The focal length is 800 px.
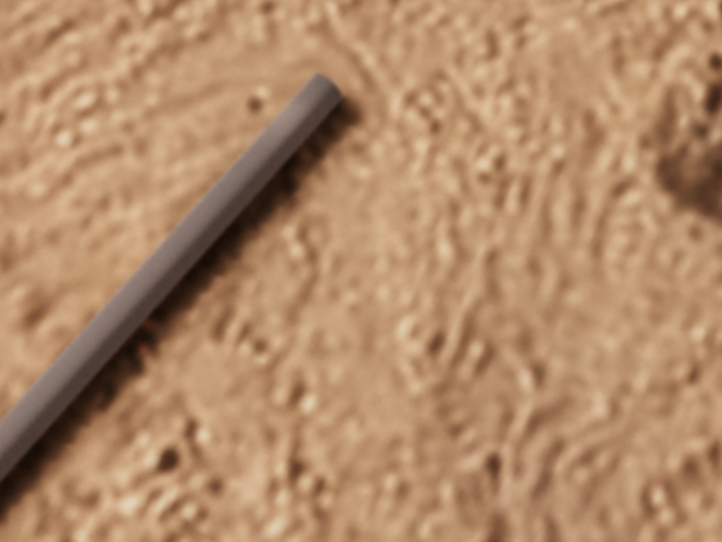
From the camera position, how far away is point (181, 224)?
0.23 m

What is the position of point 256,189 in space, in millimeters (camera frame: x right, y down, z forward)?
(-28, -22, 237)

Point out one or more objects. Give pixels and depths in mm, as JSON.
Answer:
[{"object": "grey metal rod", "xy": [312, 97], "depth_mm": 237}]

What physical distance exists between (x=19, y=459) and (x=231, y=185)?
3.59 inches

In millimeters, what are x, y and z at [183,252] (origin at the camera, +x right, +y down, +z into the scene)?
(-47, -5, 230)

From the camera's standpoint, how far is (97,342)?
0.743ft

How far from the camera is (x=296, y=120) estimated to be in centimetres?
23.6

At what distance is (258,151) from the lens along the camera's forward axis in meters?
0.23

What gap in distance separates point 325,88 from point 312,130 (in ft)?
0.04

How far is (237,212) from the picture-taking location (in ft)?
0.78

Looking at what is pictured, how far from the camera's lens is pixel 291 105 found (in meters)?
0.24

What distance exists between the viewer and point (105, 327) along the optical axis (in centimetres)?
22.7

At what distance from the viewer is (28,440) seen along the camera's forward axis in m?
0.23

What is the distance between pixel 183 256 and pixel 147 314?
0.02 meters
